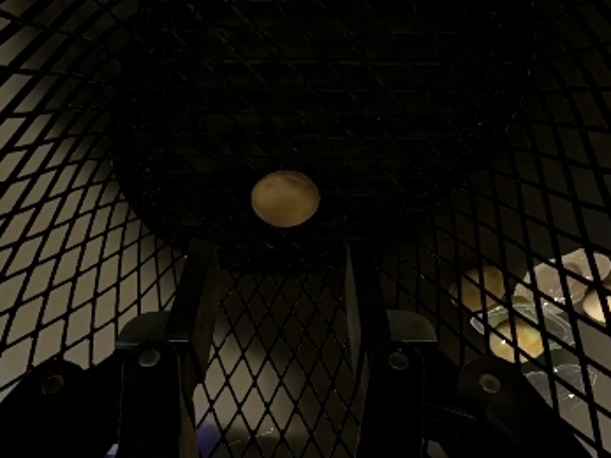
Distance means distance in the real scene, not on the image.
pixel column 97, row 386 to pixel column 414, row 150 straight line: 114 millimeters
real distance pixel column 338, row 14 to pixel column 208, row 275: 80 millimeters
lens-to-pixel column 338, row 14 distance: 110 millimeters
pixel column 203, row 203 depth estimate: 163 millimeters
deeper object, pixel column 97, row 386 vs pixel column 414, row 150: Pixel column 414, row 150
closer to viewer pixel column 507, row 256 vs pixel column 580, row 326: Pixel column 507, row 256
